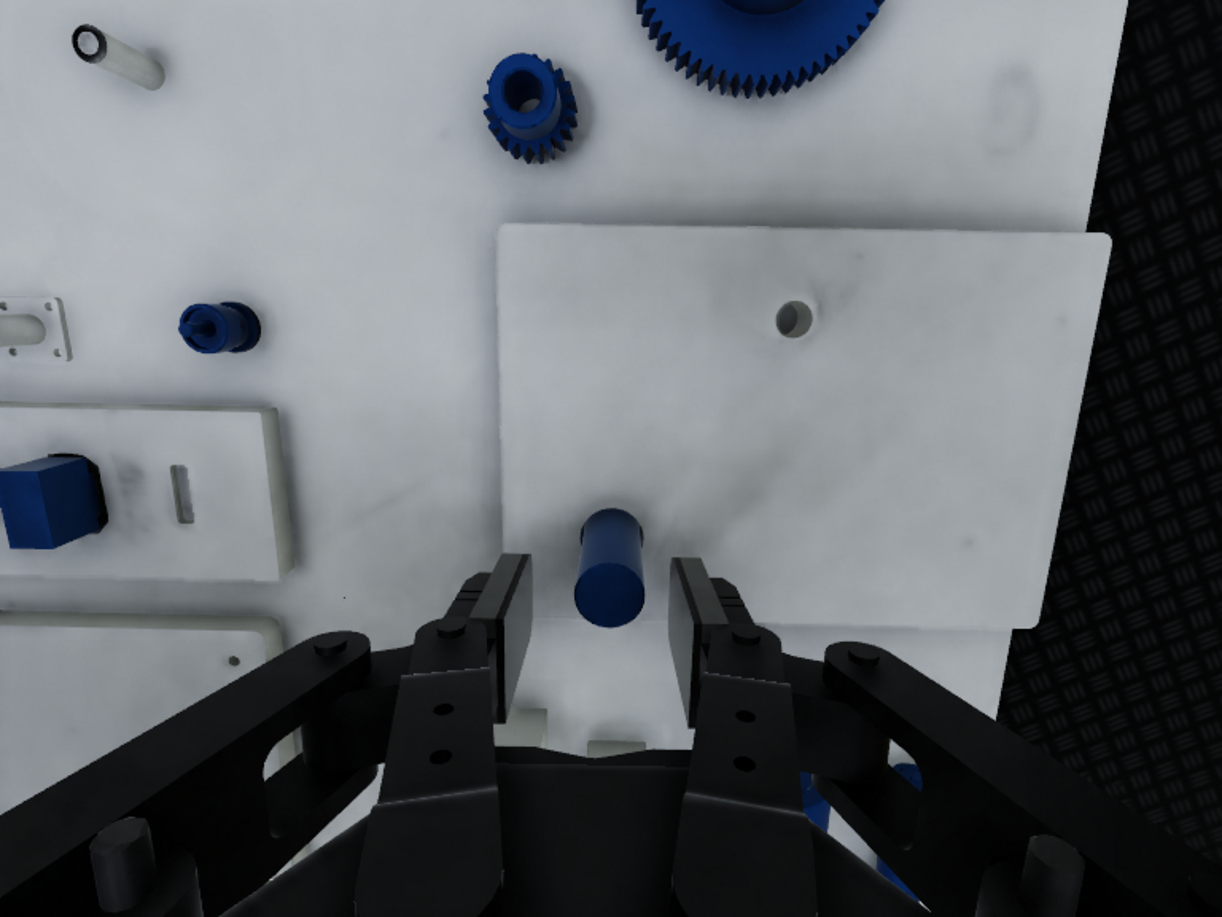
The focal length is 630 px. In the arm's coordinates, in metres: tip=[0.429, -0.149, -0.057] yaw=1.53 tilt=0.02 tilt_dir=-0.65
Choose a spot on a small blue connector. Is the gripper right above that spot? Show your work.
Small blue connector: pixel (228, 331)
Where the gripper would land: (604, 543)
Offset right in the picture: about -0.096 m
Offset up in the picture: about 0.060 m
Picture right, in the arm's axes = (cos(yaw), sin(yaw)) = (cos(1.53), sin(1.53)) = (0.041, 0.999)
Picture up, in the arm's axes = (-sin(yaw), cos(yaw)) = (-0.999, 0.041)
Move = offset right * picture right + offset up * picture up = -0.096 * (0.041, 0.999) + 0.060 * (-0.999, 0.041) = (-0.064, -0.093) m
Goal = tip + move = (0.429, -0.149) + (-0.064, -0.093) = (0.365, -0.242) m
Distance to move = sqrt((-0.064)^2 + (-0.093)^2) = 0.113 m
Lined up (within 0.02 m)? 0.113 >= 0.02, so no
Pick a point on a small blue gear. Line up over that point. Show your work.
Small blue gear: pixel (516, 81)
Where the gripper would land: (604, 543)
Offset right in the picture: about -0.022 m
Offset up in the picture: about 0.118 m
Picture right, in the arm's axes = (cos(yaw), sin(yaw)) = (cos(1.53), sin(1.53)) = (0.041, 0.999)
Picture up, in the arm's axes = (-sin(yaw), cos(yaw)) = (-0.999, 0.041)
Move = offset right * picture right + offset up * picture up = -0.022 * (0.041, 0.999) + 0.118 * (-0.999, 0.041) = (-0.119, -0.017) m
Goal = tip + move = (0.429, -0.149) + (-0.119, -0.017) = (0.310, -0.166) m
Distance to move = sqrt((-0.119)^2 + (-0.017)^2) = 0.120 m
Lined up already (within 0.02 m)? 0.120 >= 0.02, so no
